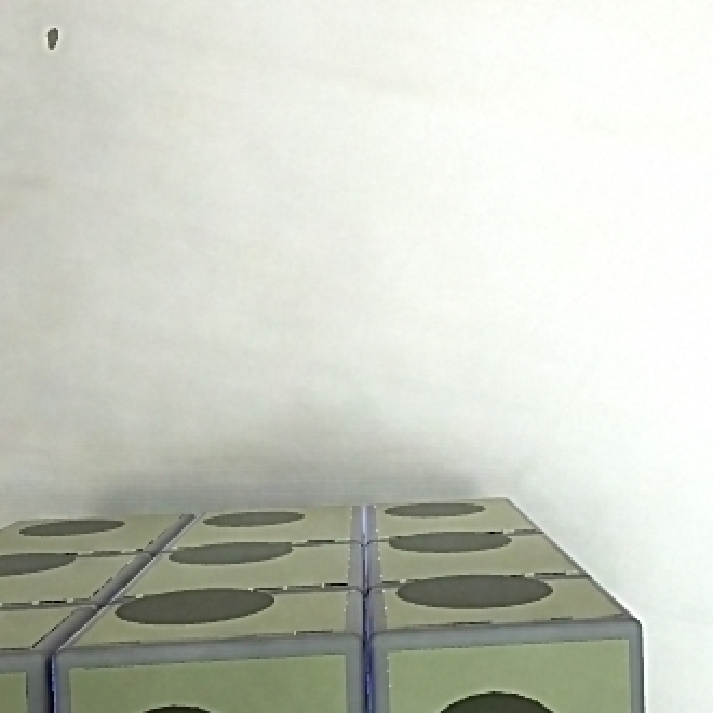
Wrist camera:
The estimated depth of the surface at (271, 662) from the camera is 2.4 in.
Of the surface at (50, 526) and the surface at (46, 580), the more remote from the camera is the surface at (50, 526).
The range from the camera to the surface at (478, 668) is 2.4 in.
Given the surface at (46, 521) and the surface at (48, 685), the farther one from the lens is the surface at (46, 521).
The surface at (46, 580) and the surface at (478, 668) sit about 1.5 in from each other.
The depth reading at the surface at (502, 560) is 3.2 in.
